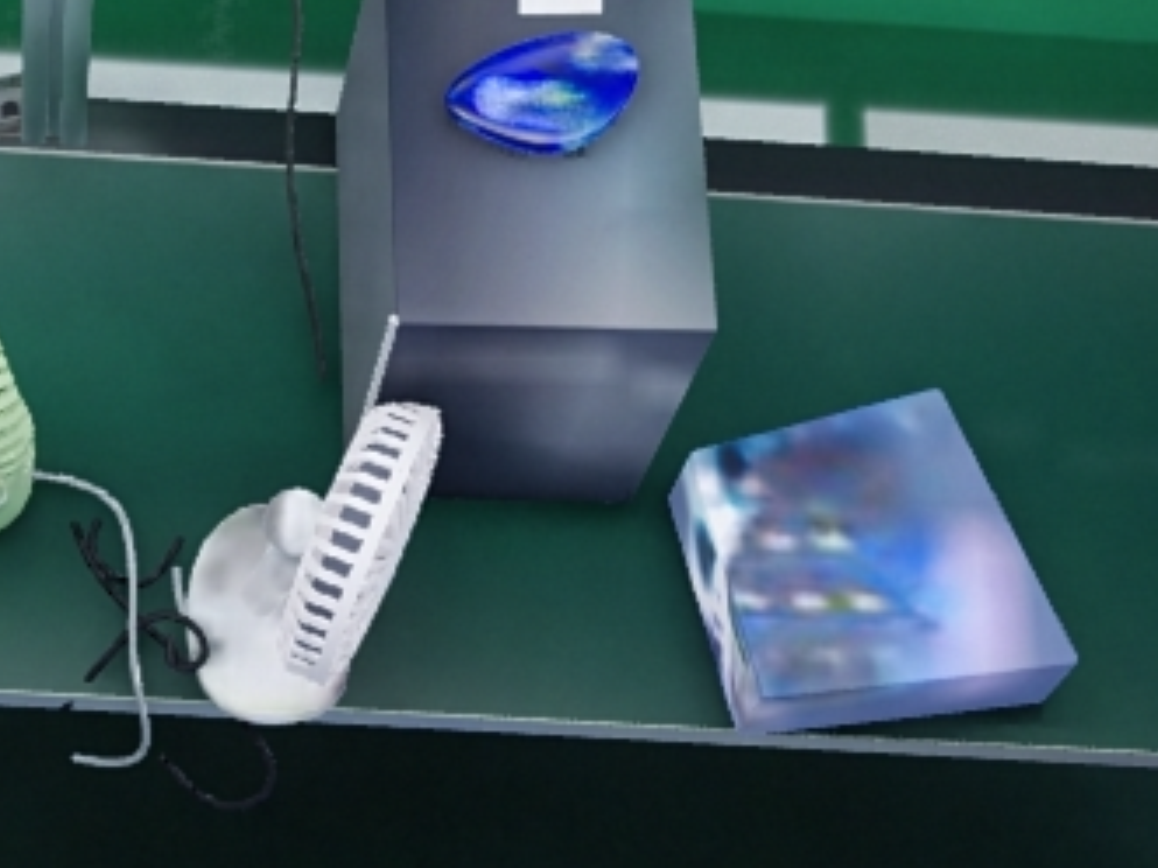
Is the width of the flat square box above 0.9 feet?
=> no
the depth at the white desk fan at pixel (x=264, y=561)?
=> ~6.4 feet
